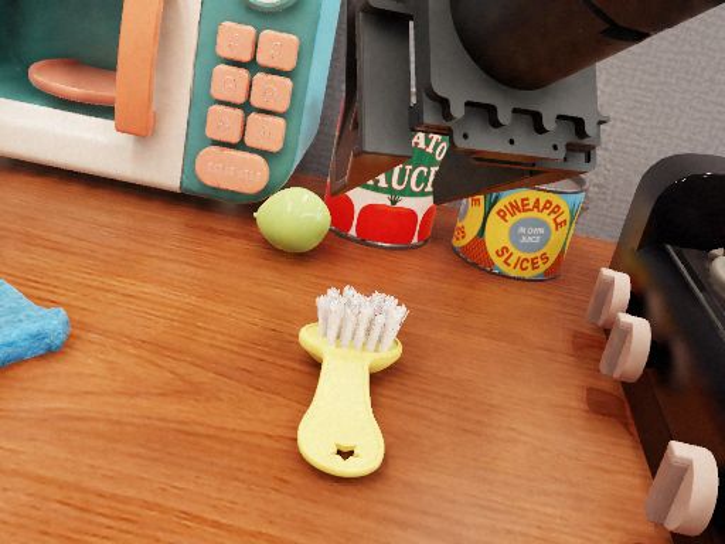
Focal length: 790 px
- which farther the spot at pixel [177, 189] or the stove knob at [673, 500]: The spot at pixel [177, 189]
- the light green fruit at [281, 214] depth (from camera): 15.9 inches
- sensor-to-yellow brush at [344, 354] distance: 12.2 inches
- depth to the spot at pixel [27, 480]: 9.2 inches
